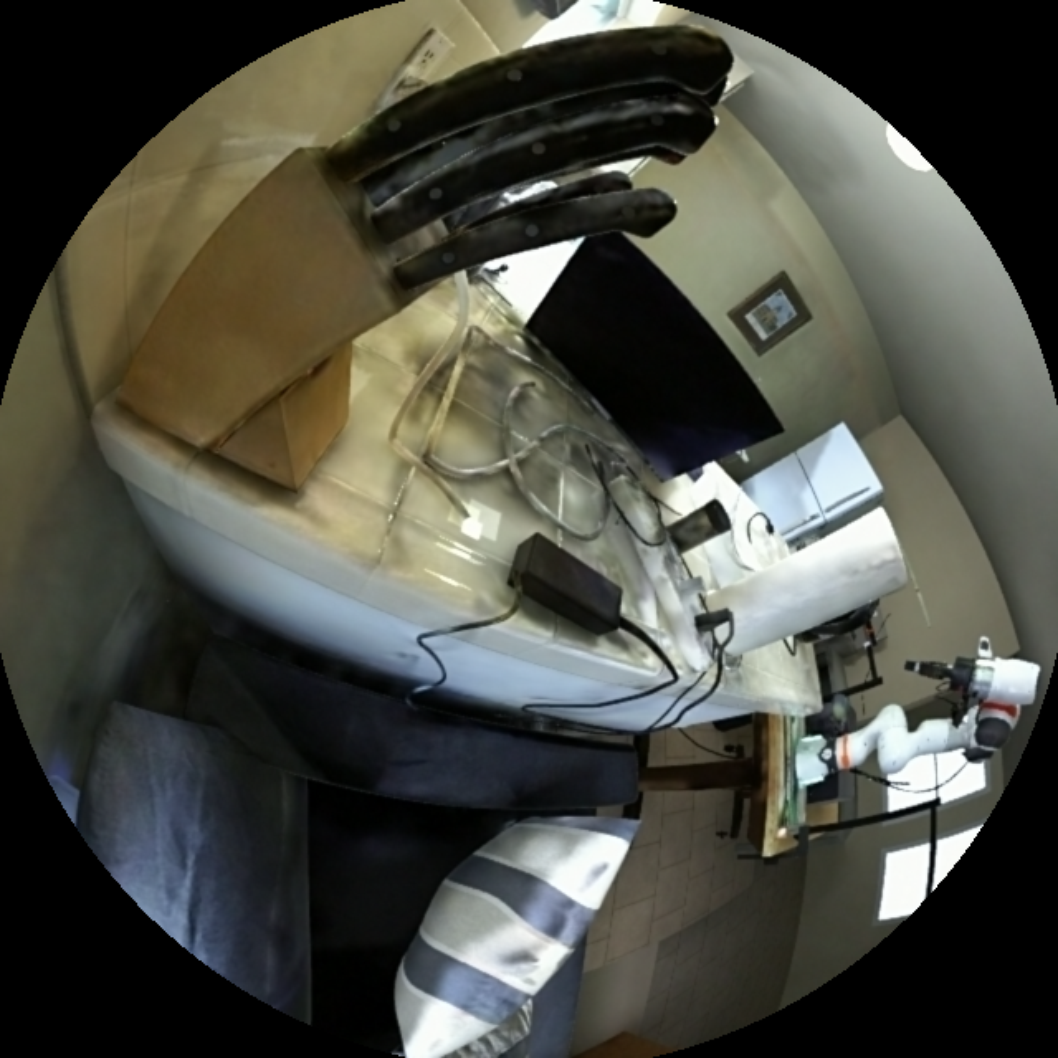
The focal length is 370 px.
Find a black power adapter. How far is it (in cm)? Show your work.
Location: (567, 592)
Endpoints: (553, 611), (582, 562)
Size in the image = √((582 − 553)² + (611 − 562)²) = 57 px
Real size ≈ 4.9 cm
Distance = focal length × real size / size in the image = 370 × 4.9 / 57 = 31.8 cm
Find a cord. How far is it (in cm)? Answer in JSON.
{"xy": [513, 352], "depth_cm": 46.4}
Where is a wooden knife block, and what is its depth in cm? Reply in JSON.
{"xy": [316, 248], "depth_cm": 9.4}
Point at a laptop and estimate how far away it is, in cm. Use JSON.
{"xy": [633, 371], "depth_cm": 45.2}
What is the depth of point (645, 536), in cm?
42.5
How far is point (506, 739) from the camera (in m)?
0.557
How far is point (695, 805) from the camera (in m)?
1.519
